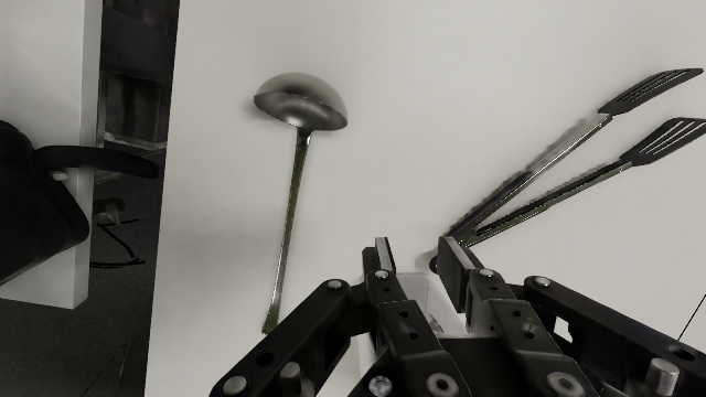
Say which is more distant from the camera: the surface at (594, 333) or the black case at (46, 220). Tell me briefly.
Answer:
The more distant is the black case at (46, 220).
Is the separation between the silver metal ladle at (289, 102) and the camera under 60 cm?
Answer:
yes
How much distance separates the camera from the surface at (462, 366)? Tell me briefly.
Answer:
About 8.0 cm.
Where along the depth axis is the surface at (659, 384), counting from the camera? Tell me briefly.
Answer:
Maybe 7.8 cm.
